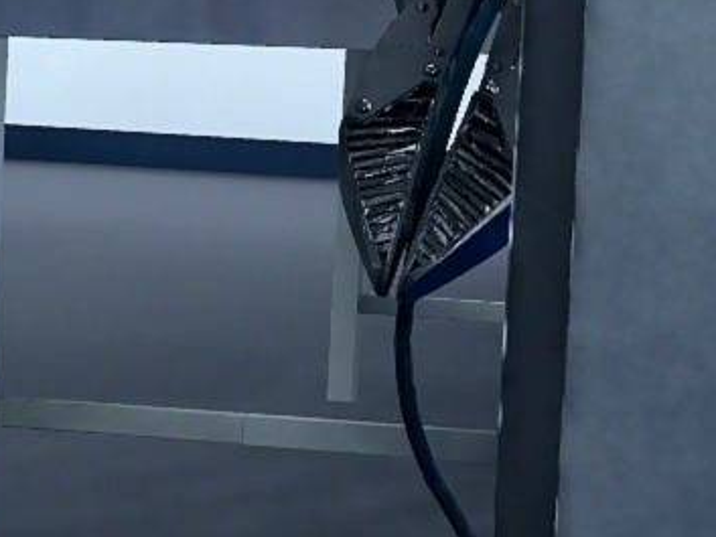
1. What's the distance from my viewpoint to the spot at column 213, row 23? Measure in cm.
250.2 cm.
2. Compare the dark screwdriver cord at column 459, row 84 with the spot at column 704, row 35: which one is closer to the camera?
The spot at column 704, row 35.
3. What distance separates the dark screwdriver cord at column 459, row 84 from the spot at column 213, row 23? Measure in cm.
133.7 cm.
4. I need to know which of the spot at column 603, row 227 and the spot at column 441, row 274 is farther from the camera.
The spot at column 441, row 274.
